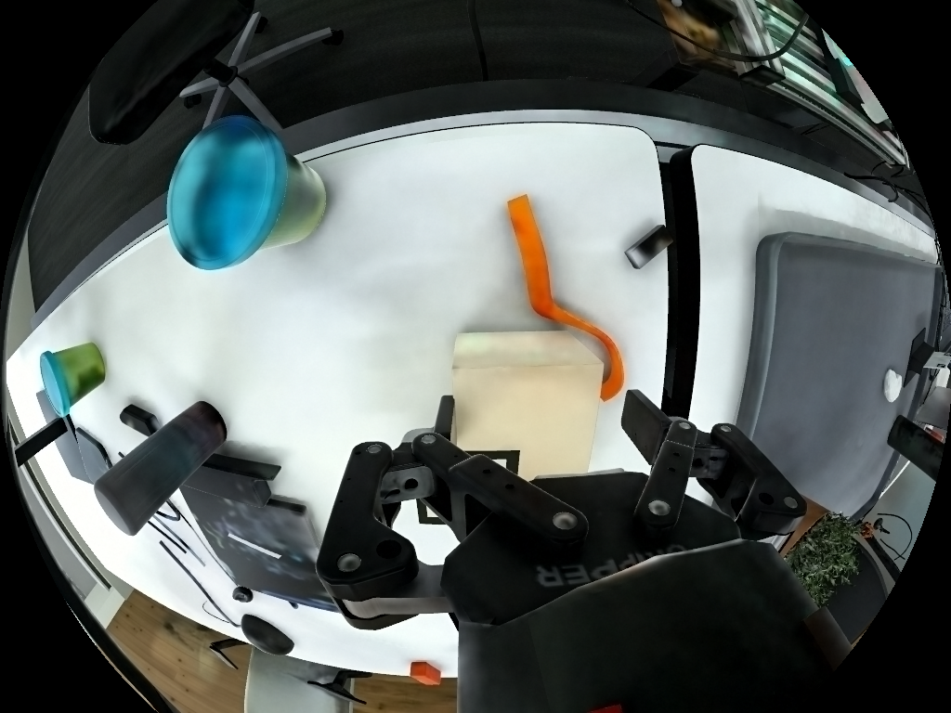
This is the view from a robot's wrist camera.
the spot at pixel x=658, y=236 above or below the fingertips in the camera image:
above
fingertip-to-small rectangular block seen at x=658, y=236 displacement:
right by 81mm, up by 90mm and forward by 35mm
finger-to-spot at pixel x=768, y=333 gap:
181mm
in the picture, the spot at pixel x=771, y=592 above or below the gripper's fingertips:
below
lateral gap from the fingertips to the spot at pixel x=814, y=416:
right by 348mm
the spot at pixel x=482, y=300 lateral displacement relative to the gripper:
left by 29mm
